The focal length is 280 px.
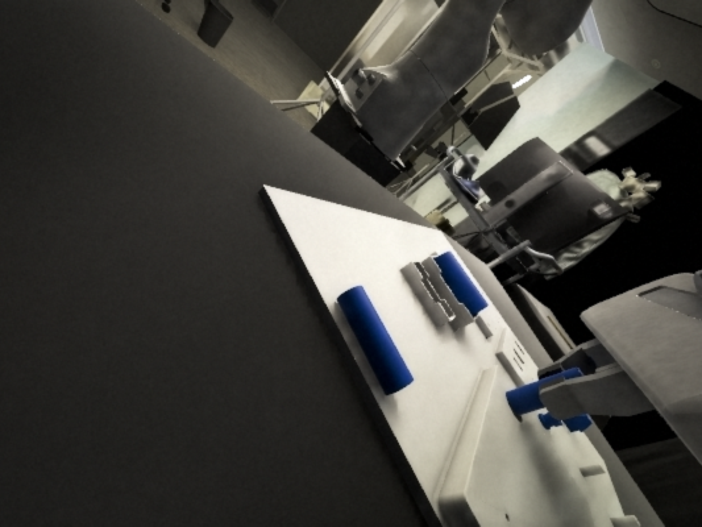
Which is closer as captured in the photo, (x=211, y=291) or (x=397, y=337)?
(x=211, y=291)

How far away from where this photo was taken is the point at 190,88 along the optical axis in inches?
6.66

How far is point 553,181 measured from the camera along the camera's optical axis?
3.887ft

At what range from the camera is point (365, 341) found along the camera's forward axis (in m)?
0.128

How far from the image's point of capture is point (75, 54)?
118 mm

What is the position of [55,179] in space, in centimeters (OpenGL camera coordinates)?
(-8.9, 2.5, -8.4)

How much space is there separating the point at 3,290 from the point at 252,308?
2.46 inches

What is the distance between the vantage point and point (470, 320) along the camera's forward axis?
234 mm

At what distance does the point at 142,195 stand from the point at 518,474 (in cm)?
21.8

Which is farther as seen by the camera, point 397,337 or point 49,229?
point 397,337

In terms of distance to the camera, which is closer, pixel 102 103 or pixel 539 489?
pixel 102 103

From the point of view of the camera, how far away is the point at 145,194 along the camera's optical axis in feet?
0.341

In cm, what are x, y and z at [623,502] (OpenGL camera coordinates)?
(34.1, -29.9, -35.3)

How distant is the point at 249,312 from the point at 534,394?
0.195 metres

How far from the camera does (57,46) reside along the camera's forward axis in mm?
113

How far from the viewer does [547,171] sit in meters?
1.214

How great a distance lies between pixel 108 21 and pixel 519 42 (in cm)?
60.2
